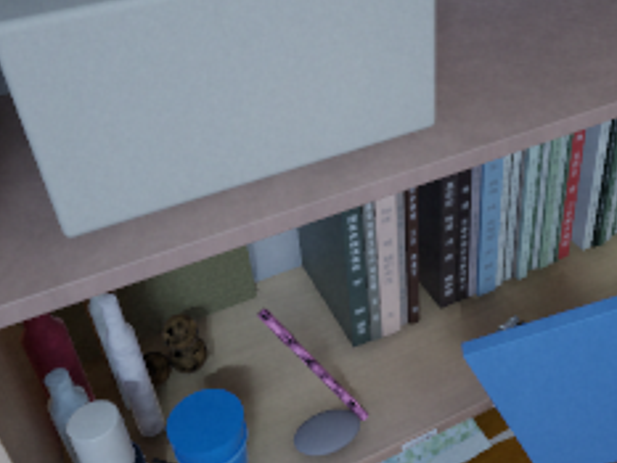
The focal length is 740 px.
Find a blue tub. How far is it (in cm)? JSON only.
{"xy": [191, 424], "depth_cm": 69.9}
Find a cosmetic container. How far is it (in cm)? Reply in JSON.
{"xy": [101, 429], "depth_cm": 60.5}
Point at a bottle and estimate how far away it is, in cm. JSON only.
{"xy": [144, 392], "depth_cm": 73.7}
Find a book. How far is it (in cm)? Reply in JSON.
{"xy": [536, 374], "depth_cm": 68.4}
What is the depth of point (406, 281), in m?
0.859
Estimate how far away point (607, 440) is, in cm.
76.0
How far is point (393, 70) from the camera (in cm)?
57.5
